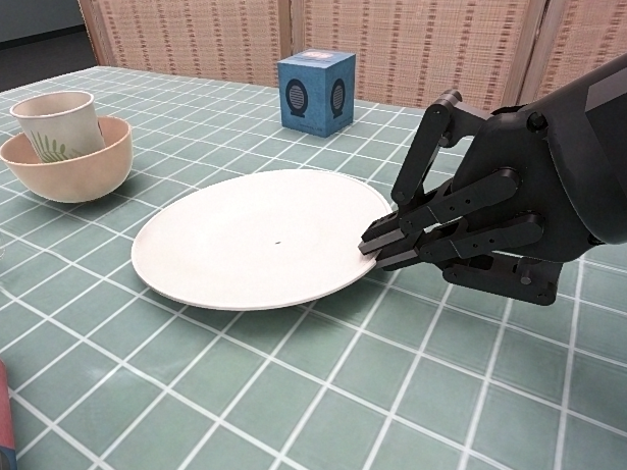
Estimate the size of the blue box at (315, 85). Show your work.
Real size ≈ 10.4 cm
Endpoints: (313, 135), (317, 50)
Size in the image = √((317 - 313)² + (135 - 50)²) = 85 px
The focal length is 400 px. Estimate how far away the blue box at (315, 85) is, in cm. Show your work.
Distance from the camera = focal length × real size / size in the image = 400 × 10.4 / 85 = 48.9 cm
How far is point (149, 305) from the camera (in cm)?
28.8
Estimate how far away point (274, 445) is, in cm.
20.5
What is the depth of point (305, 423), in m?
0.213
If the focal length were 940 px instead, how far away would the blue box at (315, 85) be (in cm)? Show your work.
Distance from the camera = focal length × real size / size in the image = 940 × 10.4 / 85 = 115.0 cm
